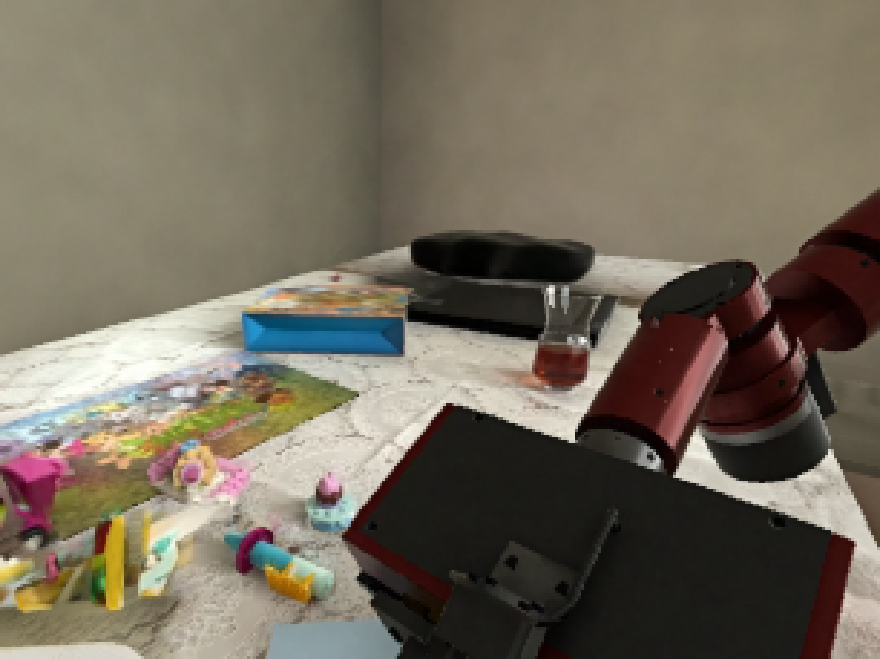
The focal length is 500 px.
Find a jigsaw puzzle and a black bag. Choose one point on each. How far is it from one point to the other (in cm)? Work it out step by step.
Jigsaw puzzle: pixel (122, 421), depth ≈ 48.6 cm
Black bag: pixel (507, 246), depth ≈ 105.5 cm
Offset in the image plane ≈ 62.8 cm
Depth offset = 105.5 − 48.6 = 56.9 cm
Total distance = √(offset in the image plane² + depth offset²) = √(62.8² + 56.9²) = 84.7 cm
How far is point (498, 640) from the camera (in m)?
0.133
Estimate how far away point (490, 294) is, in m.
0.895
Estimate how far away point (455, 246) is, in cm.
110.3
